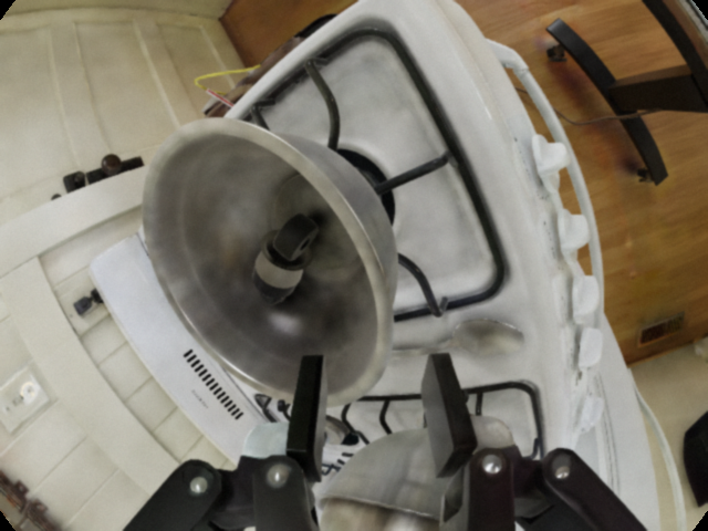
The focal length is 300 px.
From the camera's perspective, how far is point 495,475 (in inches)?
1.98

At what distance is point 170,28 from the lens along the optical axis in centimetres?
79.8

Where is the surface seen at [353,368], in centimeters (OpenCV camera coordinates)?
(0.0, 6.0, 16.6)

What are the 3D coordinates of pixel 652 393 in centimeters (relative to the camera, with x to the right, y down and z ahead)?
(140.2, 60.1, 78.9)

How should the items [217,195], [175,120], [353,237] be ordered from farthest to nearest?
[175,120], [217,195], [353,237]

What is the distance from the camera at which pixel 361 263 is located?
21.7 cm

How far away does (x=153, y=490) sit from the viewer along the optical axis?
349 millimetres

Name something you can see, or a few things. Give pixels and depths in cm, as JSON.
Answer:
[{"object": "knob", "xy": [586, 283], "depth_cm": 23.2}, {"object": "burner grate", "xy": [487, 388], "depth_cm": 26.0}, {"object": "spoon", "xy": [509, 337], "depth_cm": 21.0}]

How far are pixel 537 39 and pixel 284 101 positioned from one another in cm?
104.2

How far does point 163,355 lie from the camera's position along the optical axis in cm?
41.3

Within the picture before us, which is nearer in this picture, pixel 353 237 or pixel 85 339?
pixel 353 237

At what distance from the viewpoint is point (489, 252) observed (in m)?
0.214

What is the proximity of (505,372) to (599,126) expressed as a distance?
105.1 cm

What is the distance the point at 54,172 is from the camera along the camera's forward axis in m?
0.435

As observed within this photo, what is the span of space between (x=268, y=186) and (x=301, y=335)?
11.9 centimetres

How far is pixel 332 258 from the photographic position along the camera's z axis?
0.696 ft

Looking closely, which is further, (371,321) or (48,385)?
(48,385)

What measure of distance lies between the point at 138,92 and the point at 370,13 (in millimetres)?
960
